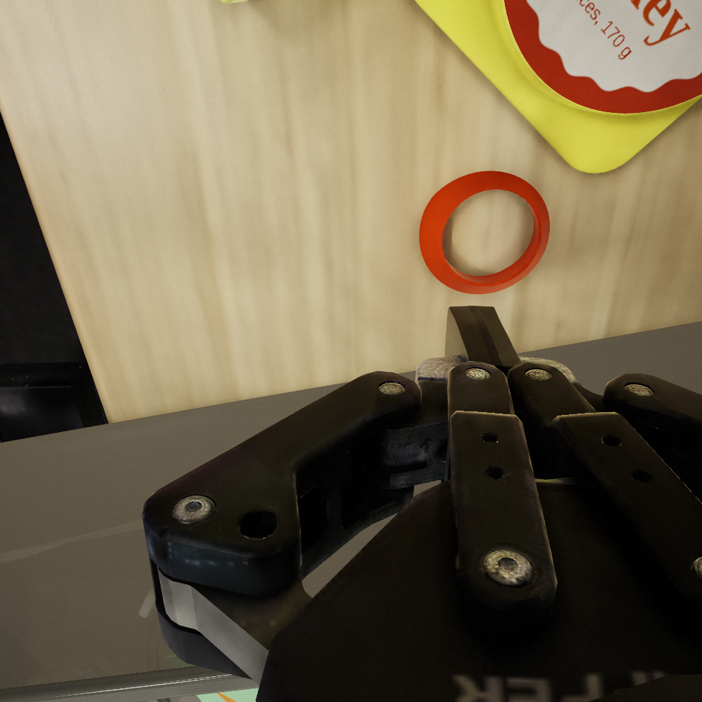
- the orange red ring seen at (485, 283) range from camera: 213 mm.
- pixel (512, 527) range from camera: 80 mm.
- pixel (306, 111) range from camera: 190 mm.
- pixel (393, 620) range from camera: 75 mm.
